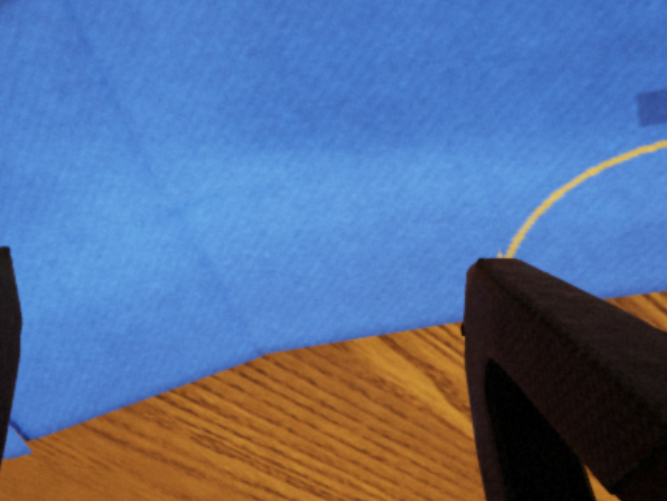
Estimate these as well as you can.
- Is the point at <132, 45> more than 0.1 m from where the picture was taken? Yes or no?
= yes
- in the picture how much farther away the point at <142, 271> is than the point at <527, 402>
Use metres.
= 0.190
- is the camera less than 0.63 m away from the point at <324, 103>
Yes or no?
= yes
- what's the gap in depth from the point at <642, 50> to the point at <251, 325>
Use metres.
= 0.077
- If I'm looking through this camera, how far away is the point at <38, 14>? Use metres.
= 0.254
- Please give distance of the point at <132, 45> from the point at <642, 50>. Use metres.
= 0.124
- Let me check the distance from the point at <38, 14> to the point at <251, 325>. Use metres.
= 0.122
- Estimate, in the real 3D scene, the distance from the point at <527, 402> to the point at <324, 103>. Use metres.
= 0.159
